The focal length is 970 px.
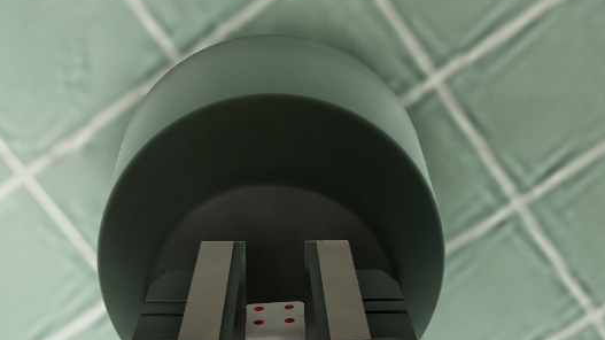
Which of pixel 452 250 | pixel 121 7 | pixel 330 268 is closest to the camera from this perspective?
pixel 330 268

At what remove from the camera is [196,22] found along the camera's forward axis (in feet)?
0.749

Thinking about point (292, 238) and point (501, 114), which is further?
point (501, 114)

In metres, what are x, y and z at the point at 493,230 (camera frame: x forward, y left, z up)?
(0.246, -0.049, -0.015)

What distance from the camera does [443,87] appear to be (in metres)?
0.235

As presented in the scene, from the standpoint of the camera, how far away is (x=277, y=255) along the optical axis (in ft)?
0.569

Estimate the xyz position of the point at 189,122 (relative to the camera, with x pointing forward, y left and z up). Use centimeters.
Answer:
(18.2, 2.1, 0.9)

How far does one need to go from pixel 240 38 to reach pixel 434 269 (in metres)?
0.075

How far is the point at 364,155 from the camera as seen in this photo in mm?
180

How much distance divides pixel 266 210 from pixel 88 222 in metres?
0.085

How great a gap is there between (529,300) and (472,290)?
0.051ft

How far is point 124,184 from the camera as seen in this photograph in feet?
0.605

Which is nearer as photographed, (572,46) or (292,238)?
(292,238)

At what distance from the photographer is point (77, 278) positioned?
24.6 cm

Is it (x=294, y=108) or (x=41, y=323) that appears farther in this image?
(x=41, y=323)

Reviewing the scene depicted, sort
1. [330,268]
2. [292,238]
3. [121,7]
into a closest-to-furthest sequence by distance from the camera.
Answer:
[330,268] → [292,238] → [121,7]

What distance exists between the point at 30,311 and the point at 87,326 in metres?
0.015

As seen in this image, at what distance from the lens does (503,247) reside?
248 millimetres

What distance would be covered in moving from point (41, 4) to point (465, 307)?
129 mm

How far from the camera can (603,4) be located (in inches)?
9.06

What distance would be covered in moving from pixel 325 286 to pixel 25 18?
0.125m

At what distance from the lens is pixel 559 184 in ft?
0.798

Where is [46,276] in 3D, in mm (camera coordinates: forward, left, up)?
(246, 65, -27)
